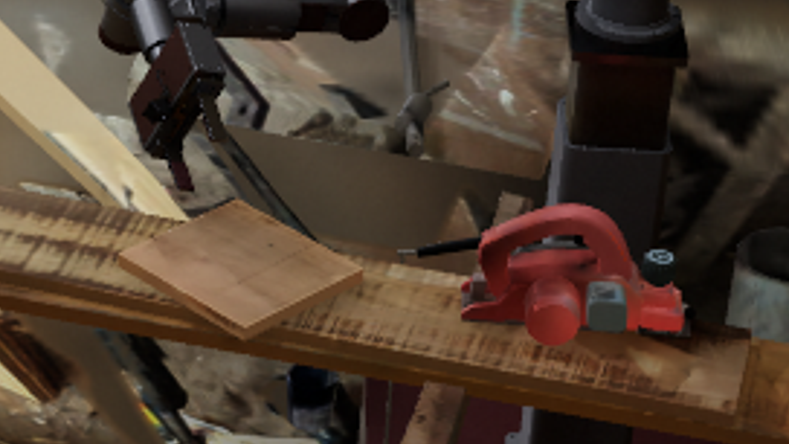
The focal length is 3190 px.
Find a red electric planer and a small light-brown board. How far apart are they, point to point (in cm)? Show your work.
Red electric planer: pixel (555, 288), depth ≈ 374.0 cm
Small light-brown board: pixel (253, 262), depth ≈ 385.6 cm
Gap in the image plane ≈ 35.6 cm
Depth gap = 385.6 - 374.0 = 11.6 cm
Straight-line distance = √(gap in the image plane² + depth gap²) = √(35.6² + 11.6²) = 37.4 cm
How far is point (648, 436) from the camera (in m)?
4.61
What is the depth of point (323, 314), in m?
3.80
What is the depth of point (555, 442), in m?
4.39
